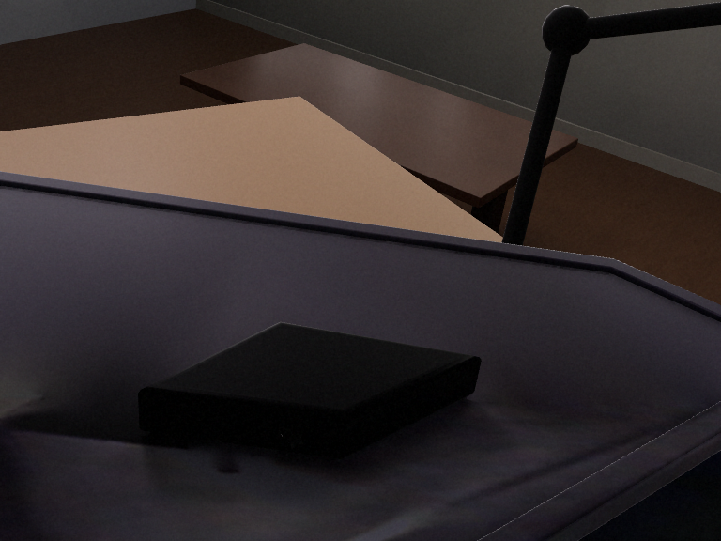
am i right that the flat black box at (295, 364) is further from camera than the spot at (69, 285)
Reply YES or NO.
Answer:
NO.
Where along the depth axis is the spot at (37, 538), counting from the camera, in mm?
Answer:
Depth: 338 mm.
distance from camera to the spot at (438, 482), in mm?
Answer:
Its depth is about 389 mm.
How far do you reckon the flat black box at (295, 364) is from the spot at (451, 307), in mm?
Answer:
~146 mm
